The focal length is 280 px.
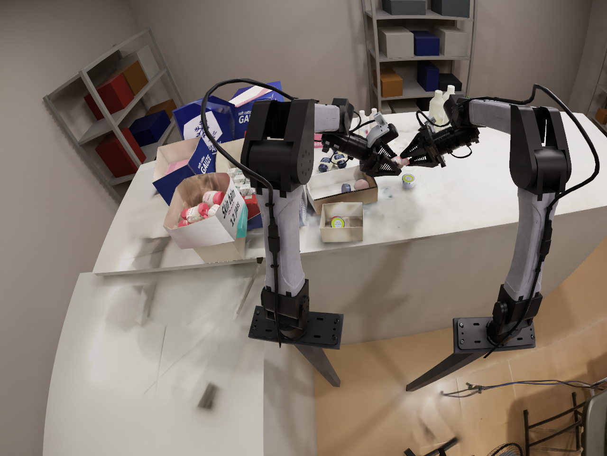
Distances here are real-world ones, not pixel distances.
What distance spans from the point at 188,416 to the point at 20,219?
4.888 feet

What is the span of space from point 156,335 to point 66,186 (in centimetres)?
146.5

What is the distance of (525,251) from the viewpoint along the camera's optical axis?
36.1cm

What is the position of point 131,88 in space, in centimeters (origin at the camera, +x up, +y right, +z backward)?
(103.2, -127.4, -163.5)

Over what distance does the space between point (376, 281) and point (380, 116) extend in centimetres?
61.8

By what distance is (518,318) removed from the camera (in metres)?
0.392

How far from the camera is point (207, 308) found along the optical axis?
2.494ft

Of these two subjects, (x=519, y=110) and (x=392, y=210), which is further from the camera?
(x=392, y=210)

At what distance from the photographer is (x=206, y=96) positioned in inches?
11.93

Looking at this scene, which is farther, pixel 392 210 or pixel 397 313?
pixel 397 313

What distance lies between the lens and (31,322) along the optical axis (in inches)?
39.07

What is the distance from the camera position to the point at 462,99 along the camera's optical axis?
492 mm

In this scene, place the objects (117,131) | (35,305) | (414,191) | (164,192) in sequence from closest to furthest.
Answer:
1. (164,192)
2. (414,191)
3. (35,305)
4. (117,131)

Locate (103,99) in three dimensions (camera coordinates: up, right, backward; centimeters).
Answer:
(89.6, -139.9, -147.8)

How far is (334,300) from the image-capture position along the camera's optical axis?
3.725 feet

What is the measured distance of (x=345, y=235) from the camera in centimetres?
71.0

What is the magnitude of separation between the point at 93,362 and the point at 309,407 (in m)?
1.110
